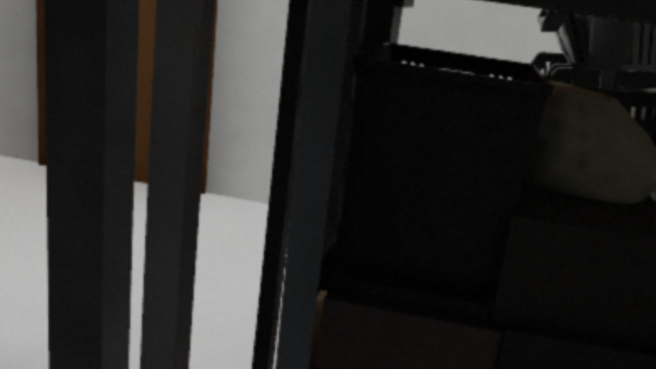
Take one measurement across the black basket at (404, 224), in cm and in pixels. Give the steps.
Real size ≈ 17.3 cm
Edges: (352, 156), (522, 182)
Apparent size = √((522 - 352)² + (182 - 156)²) = 172 px
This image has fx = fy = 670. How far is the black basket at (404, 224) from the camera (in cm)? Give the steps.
Depth = focal length × real size / apparent size = 670 × 17.3 / 172 = 67.4 cm
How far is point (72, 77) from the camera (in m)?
1.45
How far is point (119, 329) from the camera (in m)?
1.72
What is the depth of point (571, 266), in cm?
67.3
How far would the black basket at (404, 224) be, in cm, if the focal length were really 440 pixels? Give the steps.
Depth = focal length × real size / apparent size = 440 × 17.3 / 172 = 44.3 cm
